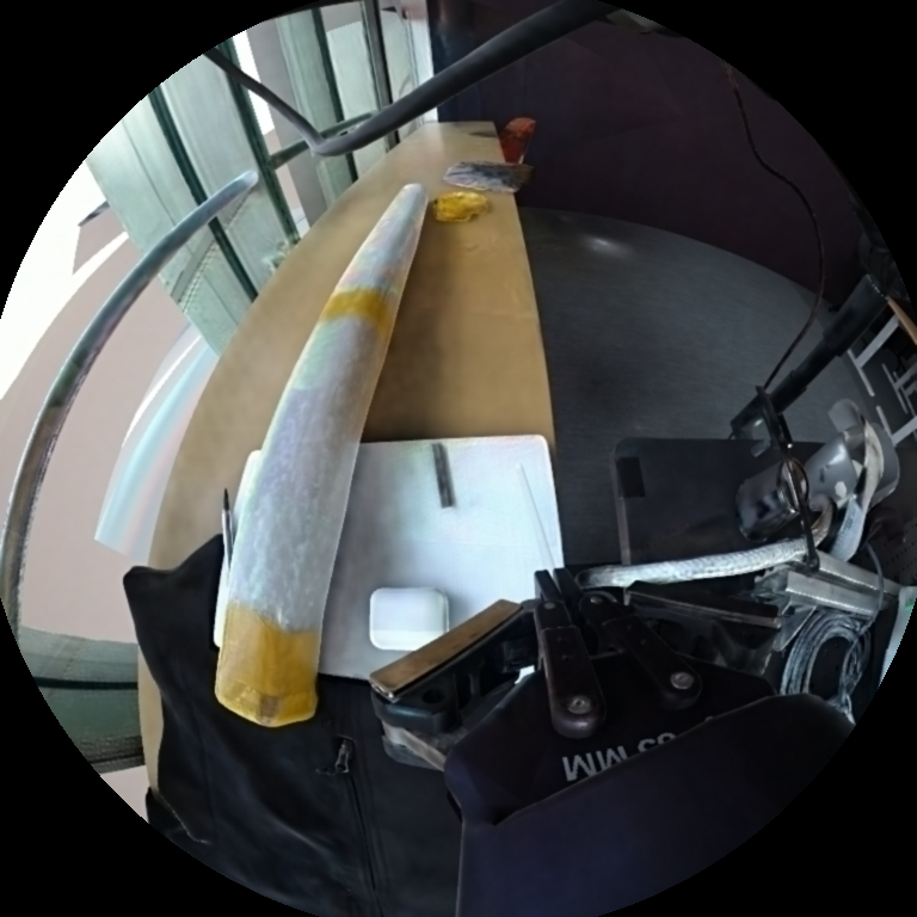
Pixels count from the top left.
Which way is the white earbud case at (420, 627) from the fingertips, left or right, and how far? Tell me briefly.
My estimate is 2.9 inches to the left.
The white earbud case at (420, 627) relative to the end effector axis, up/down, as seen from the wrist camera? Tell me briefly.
The white earbud case at (420, 627) is 1.8 inches down.
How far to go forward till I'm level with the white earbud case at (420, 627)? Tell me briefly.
Estimated 1.3 inches.
